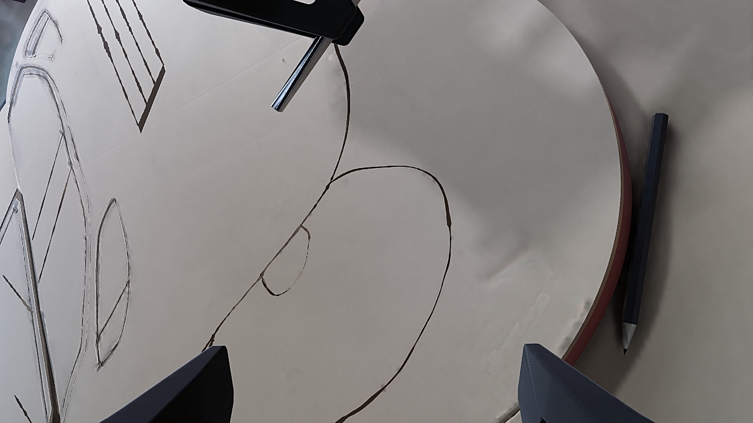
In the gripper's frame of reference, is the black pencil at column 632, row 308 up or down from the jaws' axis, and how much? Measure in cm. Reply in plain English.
In the gripper's frame, the vertical correction needed to align with the black pencil at column 632, row 308 is 7.0 cm down.
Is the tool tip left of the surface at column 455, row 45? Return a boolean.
true
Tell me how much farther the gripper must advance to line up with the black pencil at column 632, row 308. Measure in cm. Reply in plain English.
Only counting the approach direction, the black pencil at column 632, row 308 is forward of the fingertip plane by 11.8 cm.
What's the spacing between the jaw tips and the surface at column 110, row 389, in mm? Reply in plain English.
The surface at column 110, row 389 lies roughly 395 mm from the fingertips.
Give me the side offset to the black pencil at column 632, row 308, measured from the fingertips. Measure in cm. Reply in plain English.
The side offset from the fingertips to the black pencil at column 632, row 308 works out to 11.6 cm right.
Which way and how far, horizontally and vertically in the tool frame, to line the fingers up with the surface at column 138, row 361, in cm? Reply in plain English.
In gripper coordinates, pointing the fingers straight at the surface at column 138, row 361 calls for a shift of 18.1 cm left and 20.7 cm down.
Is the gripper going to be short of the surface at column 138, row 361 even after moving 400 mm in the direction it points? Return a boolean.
false
